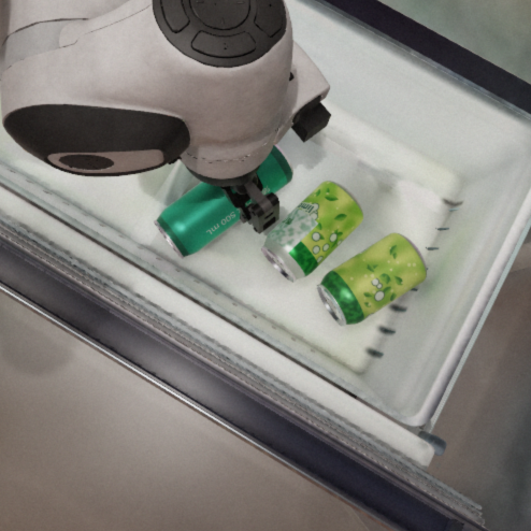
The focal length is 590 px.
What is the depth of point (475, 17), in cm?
47.2
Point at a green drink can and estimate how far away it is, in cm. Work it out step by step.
Position in the image: (313, 218)
Edge pixels: (275, 268), (350, 192)
Size in the image = sqrt((350 - 275)^2 + (268 - 192)^2) = 107 px
Physical size ≈ 12.5 cm
Depth = focal length * physical size / size in the image = 590 * 12.5 / 107 = 68.9 cm
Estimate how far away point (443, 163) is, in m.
0.738
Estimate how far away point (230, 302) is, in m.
0.660
